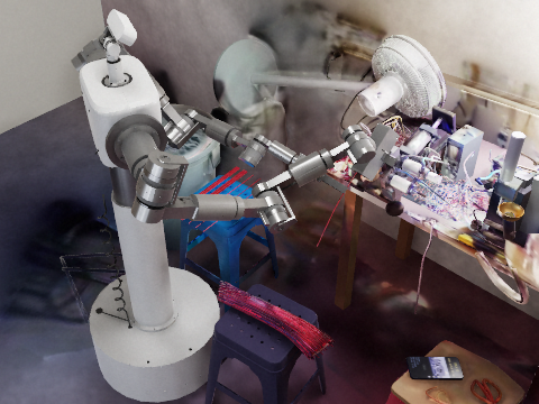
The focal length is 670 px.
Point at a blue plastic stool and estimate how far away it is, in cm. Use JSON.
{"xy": [224, 237], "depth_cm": 267.5}
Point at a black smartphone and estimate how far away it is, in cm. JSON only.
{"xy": [442, 370], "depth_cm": 205.4}
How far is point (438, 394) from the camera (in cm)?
200.4
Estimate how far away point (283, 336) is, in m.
2.244
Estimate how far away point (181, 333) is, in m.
2.502
